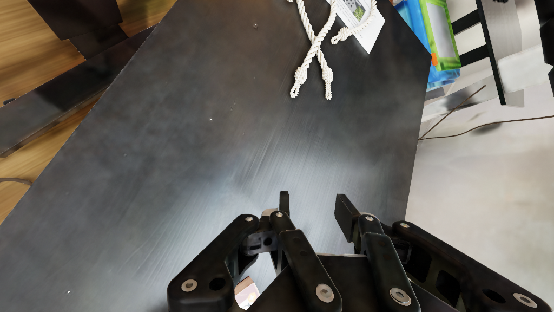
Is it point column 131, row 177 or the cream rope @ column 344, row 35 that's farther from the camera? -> cream rope @ column 344, row 35
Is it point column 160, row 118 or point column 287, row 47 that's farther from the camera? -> point column 287, row 47
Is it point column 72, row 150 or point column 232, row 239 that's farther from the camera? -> point column 72, row 150
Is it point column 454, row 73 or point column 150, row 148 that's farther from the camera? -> point column 454, row 73
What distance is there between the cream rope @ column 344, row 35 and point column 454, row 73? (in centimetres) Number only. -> 63.7
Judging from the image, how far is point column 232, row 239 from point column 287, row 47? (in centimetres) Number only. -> 31.7
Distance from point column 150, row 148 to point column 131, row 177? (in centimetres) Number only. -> 3.6
